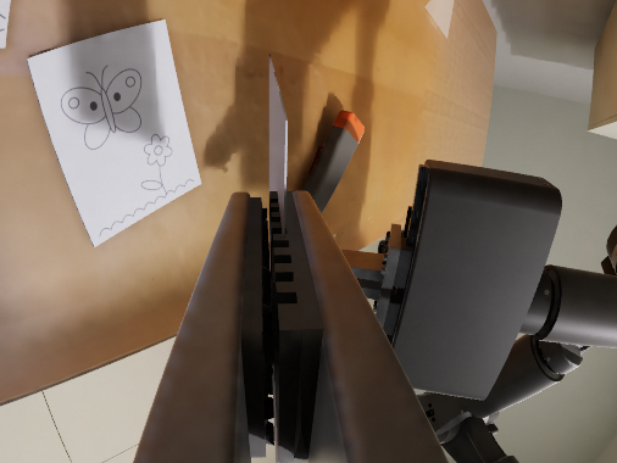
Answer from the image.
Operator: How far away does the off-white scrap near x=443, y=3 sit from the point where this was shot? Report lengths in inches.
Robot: 23.3
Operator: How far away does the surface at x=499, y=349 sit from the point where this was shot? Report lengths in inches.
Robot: 7.7
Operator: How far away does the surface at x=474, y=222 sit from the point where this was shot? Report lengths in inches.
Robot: 6.8
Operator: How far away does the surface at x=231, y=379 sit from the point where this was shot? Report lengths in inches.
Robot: 1.0
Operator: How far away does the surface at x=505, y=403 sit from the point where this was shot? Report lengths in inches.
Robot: 12.1
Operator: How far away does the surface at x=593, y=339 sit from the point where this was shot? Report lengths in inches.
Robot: 7.0
